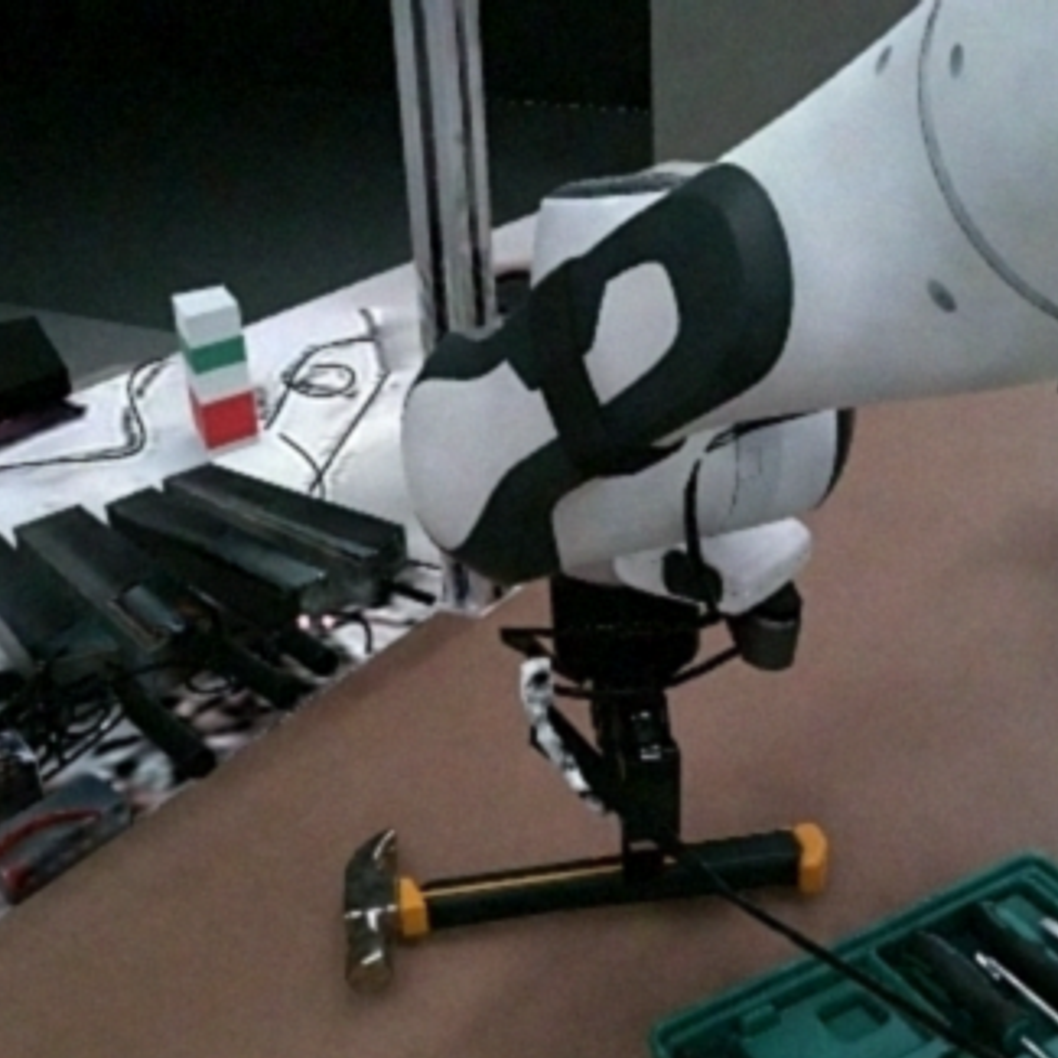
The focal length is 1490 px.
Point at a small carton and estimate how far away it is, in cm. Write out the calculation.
Location: (200, 340)
Endpoints: (202, 290), (231, 451)
Apparent size = √((231 - 202)² + (451 - 290)²) = 164 px
True size ≈ 15.5 cm
Distance from the camera = focal length · true size / apparent size = 1490 · 15.5 / 164 = 140.8 cm
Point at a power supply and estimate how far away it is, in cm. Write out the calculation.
Location: (27, 603)
Endpoints: (0, 644), (55, 586)
Apparent size = √((55 - 0)² + (644 - 586)²) = 80 px
True size ≈ 5.8 cm
Distance from the camera = focal length · true size / apparent size = 1490 · 5.8 / 80 = 108.0 cm
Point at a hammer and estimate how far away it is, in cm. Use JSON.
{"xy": [444, 906], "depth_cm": 80.4}
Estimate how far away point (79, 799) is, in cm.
90.0
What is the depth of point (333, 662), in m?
1.05
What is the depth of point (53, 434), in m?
1.50
